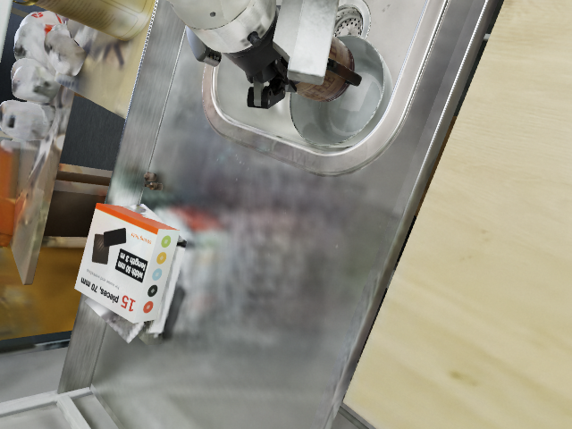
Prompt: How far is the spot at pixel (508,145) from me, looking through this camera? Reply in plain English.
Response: The distance from the camera to the spot at pixel (508,145) is 0.448 metres.

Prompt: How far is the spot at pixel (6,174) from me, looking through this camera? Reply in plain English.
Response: The distance from the camera to the spot at pixel (6,174) is 1.407 metres.

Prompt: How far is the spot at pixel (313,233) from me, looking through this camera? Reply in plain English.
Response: The distance from the camera to the spot at pixel (313,233) is 0.602 metres.

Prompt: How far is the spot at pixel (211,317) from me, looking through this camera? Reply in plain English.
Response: The distance from the camera to the spot at pixel (211,317) is 0.722 metres.

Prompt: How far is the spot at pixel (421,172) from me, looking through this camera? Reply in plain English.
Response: The distance from the camera to the spot at pixel (421,172) is 0.511 metres.

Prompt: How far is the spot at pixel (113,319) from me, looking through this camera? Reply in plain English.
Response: The distance from the camera to the spot at pixel (113,319) is 0.818 metres.

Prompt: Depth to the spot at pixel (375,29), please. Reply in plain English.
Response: Looking through the camera, the spot at pixel (375,29) is about 0.729 metres away.

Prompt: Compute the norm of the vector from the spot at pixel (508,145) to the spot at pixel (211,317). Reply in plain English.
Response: The spot at pixel (508,145) and the spot at pixel (211,317) are 0.503 metres apart.

